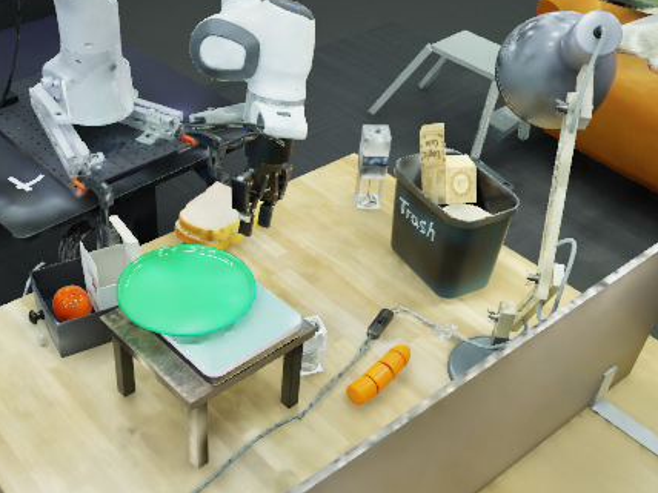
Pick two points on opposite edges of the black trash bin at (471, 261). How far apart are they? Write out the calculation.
Actual size ≈ 18.9 cm
Edge pixels: (392, 222), (507, 232)
Size in pixels = sqrt((507 - 392)^2 + (232 - 222)^2) = 115 px
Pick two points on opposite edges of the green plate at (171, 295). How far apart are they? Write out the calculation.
Actual size ≈ 17.9 cm
Edge pixels: (115, 290), (256, 290)
Size in pixels = 256 - 115 = 141 px
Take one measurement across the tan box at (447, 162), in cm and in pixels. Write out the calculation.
Actual size ≈ 7.8 cm
Edge pixels: (421, 164), (471, 162)
Size in pixels = sqrt((471 - 421)^2 + (164 - 162)^2) = 50 px
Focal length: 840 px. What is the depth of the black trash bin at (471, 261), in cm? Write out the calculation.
Distance = focal length * actual size / size in pixels = 840 * 18.9 / 115 = 138.1 cm
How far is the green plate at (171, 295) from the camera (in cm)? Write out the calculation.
Distance = focal length * actual size / size in pixels = 840 * 17.9 / 141 = 106.6 cm
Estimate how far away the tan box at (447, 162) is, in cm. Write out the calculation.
Distance = focal length * actual size / size in pixels = 840 * 7.8 / 50 = 131.0 cm
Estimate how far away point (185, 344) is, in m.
1.017
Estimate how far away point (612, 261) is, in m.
2.581
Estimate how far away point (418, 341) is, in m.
1.273
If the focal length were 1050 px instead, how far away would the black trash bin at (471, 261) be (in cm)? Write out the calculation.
Distance = focal length * actual size / size in pixels = 1050 * 18.9 / 115 = 172.6 cm
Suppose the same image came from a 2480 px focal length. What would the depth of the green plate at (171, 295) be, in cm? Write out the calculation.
Distance = focal length * actual size / size in pixels = 2480 * 17.9 / 141 = 314.8 cm
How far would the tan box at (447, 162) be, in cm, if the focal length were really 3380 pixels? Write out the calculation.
Distance = focal length * actual size / size in pixels = 3380 * 7.8 / 50 = 527.3 cm
